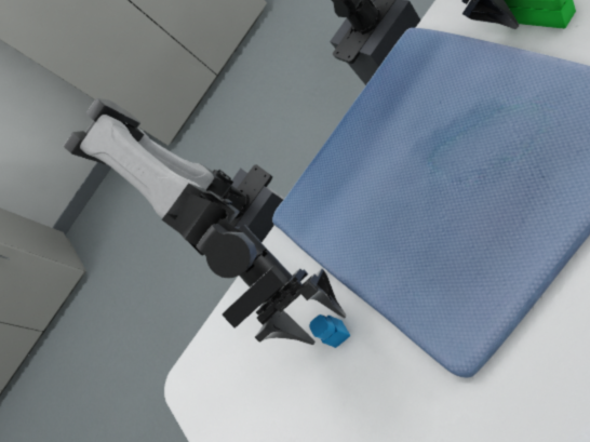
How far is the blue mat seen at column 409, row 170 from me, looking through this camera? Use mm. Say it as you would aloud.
Seven hundred ninety-three millimetres
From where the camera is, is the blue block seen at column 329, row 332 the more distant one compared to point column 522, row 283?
Yes
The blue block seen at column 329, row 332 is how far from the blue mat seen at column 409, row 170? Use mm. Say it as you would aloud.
Two hundred eighty-four millimetres
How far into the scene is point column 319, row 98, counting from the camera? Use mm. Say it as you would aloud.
Two thousand one hundred thirty-three millimetres
